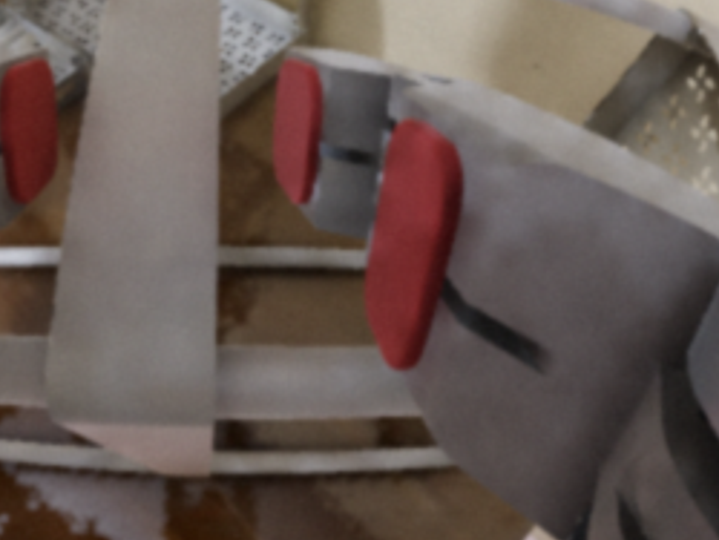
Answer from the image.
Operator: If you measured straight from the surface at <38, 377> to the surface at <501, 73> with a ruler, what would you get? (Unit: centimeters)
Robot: 47.1 centimetres
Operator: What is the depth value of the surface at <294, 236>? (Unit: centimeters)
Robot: 48.5 centimetres
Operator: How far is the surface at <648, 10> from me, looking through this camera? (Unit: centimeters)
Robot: 22.5 centimetres
